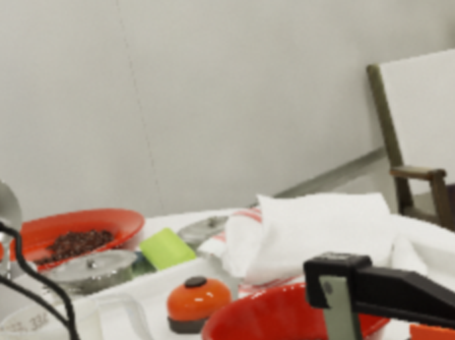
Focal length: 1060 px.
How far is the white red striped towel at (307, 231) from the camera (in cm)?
116.4
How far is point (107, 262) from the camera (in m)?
1.18
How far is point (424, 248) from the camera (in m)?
1.10
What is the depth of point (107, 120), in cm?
183.7
